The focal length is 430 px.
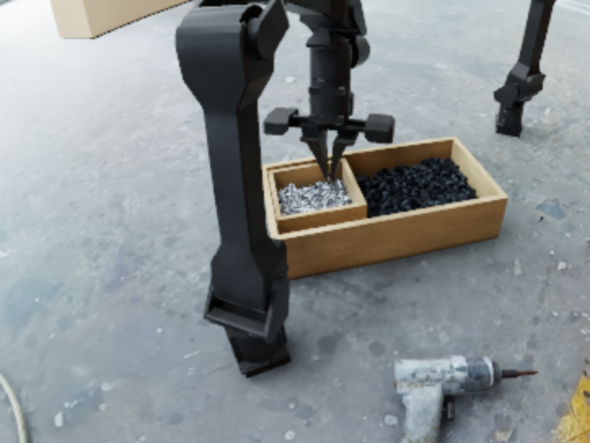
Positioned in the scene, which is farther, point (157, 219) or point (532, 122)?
point (532, 122)

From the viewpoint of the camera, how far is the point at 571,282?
56.5 cm

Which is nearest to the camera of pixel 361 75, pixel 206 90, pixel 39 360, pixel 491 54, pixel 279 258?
pixel 206 90

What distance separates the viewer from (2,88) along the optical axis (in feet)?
5.770

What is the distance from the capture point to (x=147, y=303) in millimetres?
632

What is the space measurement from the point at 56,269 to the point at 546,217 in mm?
895

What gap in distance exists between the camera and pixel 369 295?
602mm

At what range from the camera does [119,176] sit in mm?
927

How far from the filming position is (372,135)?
22.58 inches

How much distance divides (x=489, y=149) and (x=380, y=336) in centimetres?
54.0

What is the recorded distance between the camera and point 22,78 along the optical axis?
181.0 cm

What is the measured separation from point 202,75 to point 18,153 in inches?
42.94

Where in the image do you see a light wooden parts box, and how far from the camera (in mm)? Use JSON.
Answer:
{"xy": [463, 230], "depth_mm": 630}

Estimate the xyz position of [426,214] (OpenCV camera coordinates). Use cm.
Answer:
(18.7, -1.1, 59.6)

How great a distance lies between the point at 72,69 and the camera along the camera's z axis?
1.730 m

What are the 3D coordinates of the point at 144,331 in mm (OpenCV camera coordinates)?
(-221, 159, 591)

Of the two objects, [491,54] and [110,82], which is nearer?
[491,54]

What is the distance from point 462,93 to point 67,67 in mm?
1727
